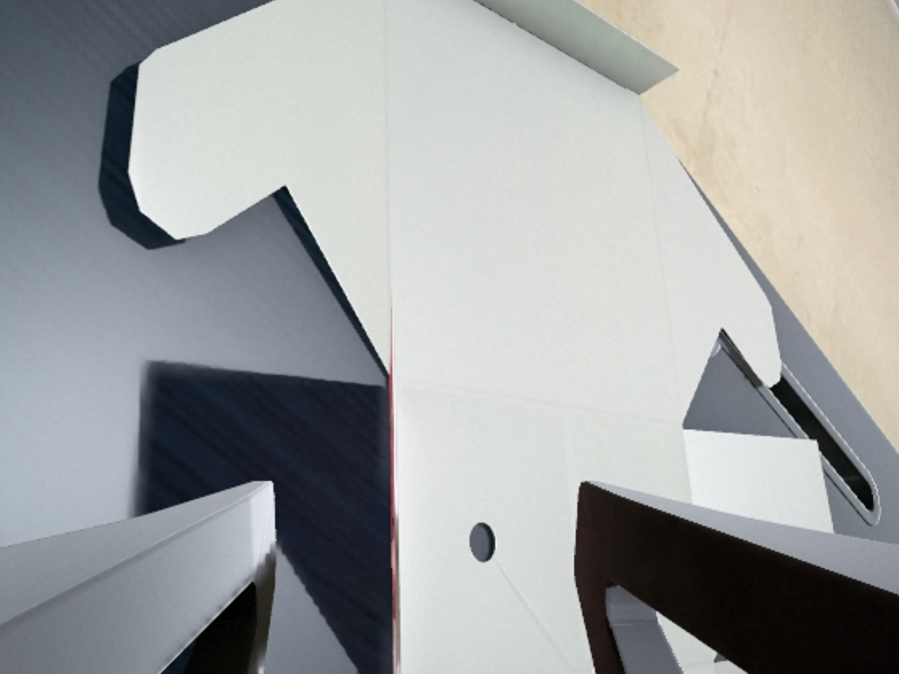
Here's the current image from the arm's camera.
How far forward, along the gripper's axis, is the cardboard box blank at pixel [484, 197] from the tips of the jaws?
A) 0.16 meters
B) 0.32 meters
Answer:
A)
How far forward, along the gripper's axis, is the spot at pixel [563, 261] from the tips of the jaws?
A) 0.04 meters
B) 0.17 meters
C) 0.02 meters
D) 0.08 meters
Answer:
B)
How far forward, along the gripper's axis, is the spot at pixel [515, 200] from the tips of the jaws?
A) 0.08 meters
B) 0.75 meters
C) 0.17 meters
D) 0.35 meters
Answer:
C)
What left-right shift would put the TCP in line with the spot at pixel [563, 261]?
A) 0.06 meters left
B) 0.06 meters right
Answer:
B)
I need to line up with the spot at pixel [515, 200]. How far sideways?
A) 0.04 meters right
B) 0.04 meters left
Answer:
A)
